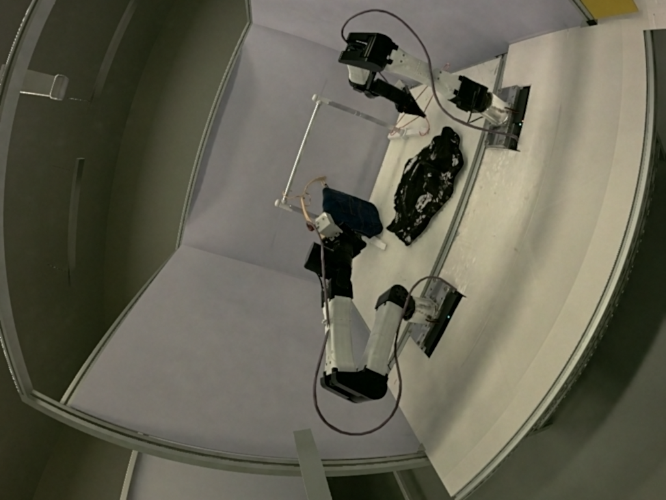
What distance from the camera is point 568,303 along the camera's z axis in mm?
408

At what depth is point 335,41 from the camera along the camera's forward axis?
1.111 m

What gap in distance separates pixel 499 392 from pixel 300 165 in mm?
1272

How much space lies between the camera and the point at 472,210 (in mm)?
738

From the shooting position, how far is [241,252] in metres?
1.434

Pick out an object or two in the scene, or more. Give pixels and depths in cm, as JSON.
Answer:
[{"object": "clothes rack", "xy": [315, 112], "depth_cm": 111.1}]

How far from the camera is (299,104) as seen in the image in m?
1.296

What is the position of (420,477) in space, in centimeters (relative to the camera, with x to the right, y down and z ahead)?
(57.0, 148.2, 140.1)

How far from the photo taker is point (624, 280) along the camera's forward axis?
63.6cm

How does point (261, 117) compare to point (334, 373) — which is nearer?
point (334, 373)

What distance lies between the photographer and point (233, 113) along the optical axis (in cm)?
124.1

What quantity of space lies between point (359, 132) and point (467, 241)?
3.018ft

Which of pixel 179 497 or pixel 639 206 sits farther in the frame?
pixel 179 497

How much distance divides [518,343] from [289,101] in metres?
1.358

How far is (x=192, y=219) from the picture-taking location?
4.377 feet

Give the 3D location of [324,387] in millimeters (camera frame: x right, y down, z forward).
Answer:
(-20, 309, 599)

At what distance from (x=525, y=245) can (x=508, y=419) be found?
0.380m

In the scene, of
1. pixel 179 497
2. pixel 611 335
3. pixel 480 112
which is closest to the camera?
pixel 480 112
